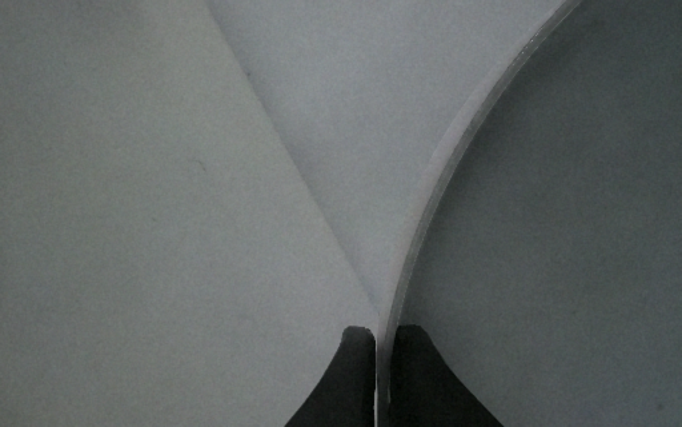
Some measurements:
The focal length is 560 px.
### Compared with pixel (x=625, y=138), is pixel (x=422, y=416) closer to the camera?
yes

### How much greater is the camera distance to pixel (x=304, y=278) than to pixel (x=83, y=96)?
61 millimetres

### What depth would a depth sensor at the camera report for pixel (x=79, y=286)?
252 millimetres

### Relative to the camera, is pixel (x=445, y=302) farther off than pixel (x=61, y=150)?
no

